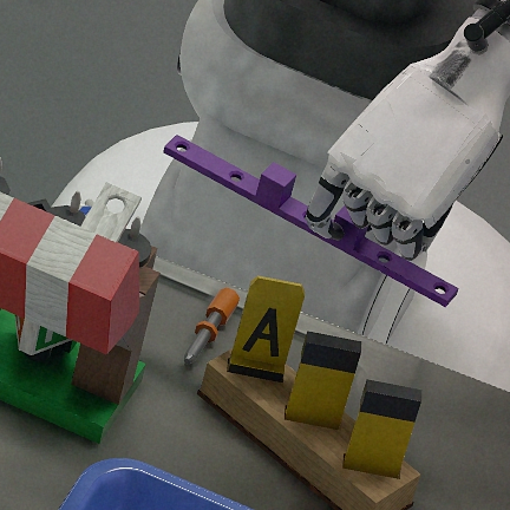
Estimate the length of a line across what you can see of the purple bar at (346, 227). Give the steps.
Real size: about 21.3 cm
Edge pixels: (177, 134), (458, 289)
Size in the image = sqrt((458 - 177)^2 + (289 - 134)^2) = 321 px
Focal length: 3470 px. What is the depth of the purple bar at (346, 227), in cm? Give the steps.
Distance = focal length * real size / size in the image = 3470 * 21.3 / 321 = 230.3 cm
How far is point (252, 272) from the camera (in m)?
2.838
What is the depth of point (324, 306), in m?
2.827
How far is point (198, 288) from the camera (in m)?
2.378
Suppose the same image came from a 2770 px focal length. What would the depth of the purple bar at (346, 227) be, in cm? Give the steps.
Distance = focal length * real size / size in the image = 2770 * 21.3 / 321 = 183.8 cm
